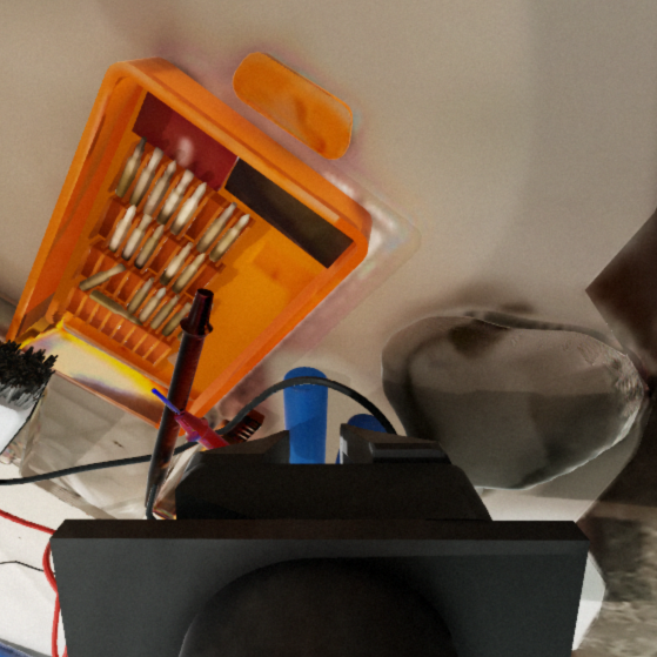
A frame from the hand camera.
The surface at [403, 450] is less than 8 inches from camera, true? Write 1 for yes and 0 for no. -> 1
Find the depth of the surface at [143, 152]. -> About 5.6 inches
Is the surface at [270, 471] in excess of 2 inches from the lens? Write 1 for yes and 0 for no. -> 1
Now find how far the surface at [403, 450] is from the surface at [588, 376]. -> About 3.1 inches
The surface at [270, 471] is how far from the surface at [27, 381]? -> About 4.5 inches
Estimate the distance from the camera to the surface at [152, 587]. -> About 3.5 inches
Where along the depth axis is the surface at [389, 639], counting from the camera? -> About 2.9 inches
